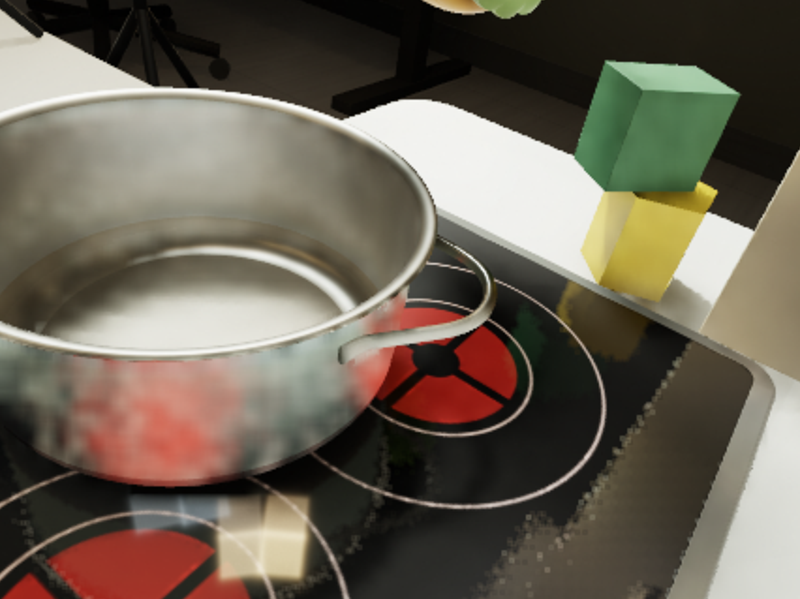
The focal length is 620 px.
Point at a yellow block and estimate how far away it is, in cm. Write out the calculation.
Position in the image: (628, 237)
Edge pixels: (597, 207), (686, 251)
Apparent size = √((686 - 597)² + (251 - 207)²) = 99 px
Physical size ≈ 3.9 cm
Distance from the camera = focal length × physical size / apparent size = 620 × 3.9 / 99 = 24.4 cm
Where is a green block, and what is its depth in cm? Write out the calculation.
Position in the image: (628, 124)
Edge pixels: (634, 191), (676, 65)
Apparent size = √((676 - 634)² + (191 - 65)²) = 133 px
Physical size ≈ 4.5 cm
Distance from the camera = focal length × physical size / apparent size = 620 × 4.5 / 133 = 21.0 cm
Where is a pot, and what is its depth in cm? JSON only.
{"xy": [213, 239], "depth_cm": 22.0}
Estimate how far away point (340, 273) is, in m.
0.214
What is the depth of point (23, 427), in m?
0.134
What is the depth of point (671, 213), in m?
0.222
